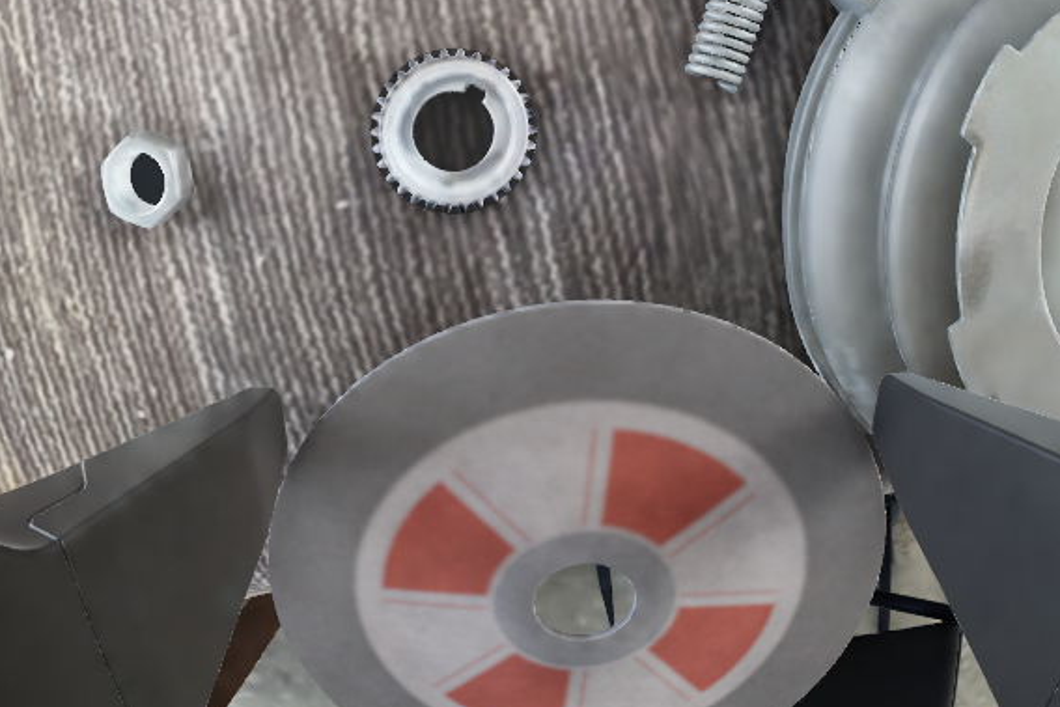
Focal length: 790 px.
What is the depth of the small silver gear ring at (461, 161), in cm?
16.6
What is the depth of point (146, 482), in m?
0.068
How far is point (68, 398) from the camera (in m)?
0.172
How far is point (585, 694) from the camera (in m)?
0.118
